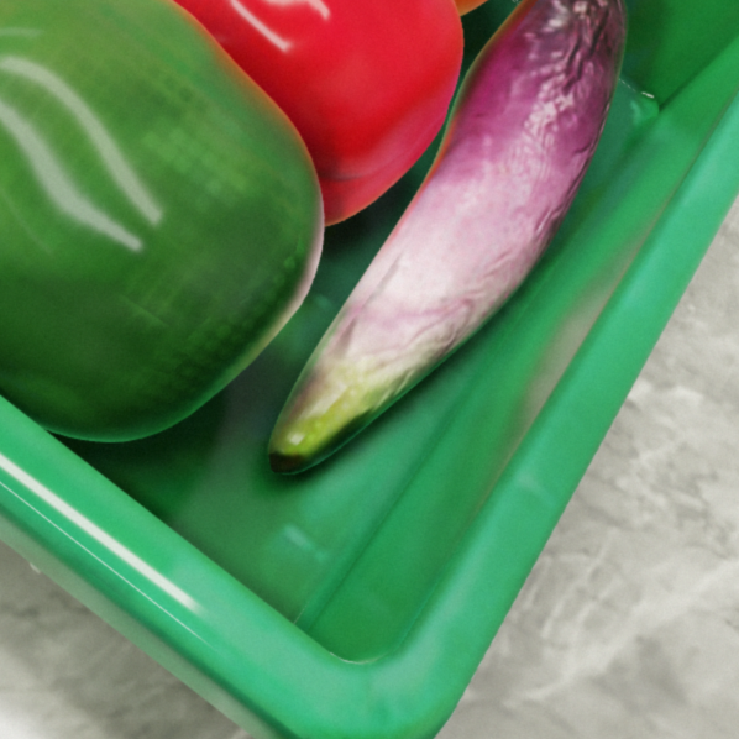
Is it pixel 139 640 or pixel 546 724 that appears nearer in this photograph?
pixel 139 640

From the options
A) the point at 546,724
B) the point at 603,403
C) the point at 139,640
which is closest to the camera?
the point at 139,640

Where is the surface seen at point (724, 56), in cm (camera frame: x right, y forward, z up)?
(9.4, 26.3, 8.3)

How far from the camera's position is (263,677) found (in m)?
0.114

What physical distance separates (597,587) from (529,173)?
95 millimetres

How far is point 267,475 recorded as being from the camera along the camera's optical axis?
192 mm

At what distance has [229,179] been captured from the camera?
138 mm

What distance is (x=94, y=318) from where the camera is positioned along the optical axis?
0.133m

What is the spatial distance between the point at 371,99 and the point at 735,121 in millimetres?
79

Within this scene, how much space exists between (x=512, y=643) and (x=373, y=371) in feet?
0.217

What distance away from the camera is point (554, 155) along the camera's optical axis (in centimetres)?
22.1

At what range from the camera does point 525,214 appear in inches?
8.36

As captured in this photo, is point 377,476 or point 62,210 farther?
point 377,476

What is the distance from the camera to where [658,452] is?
0.239 metres

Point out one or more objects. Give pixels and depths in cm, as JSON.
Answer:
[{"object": "purple eggplant", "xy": [559, 48], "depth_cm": 23.6}]

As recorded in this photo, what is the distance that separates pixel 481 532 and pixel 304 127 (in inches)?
3.41

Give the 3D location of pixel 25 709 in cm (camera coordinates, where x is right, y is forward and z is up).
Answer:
(-6.1, 15.8, -6.1)

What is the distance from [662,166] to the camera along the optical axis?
0.220 meters
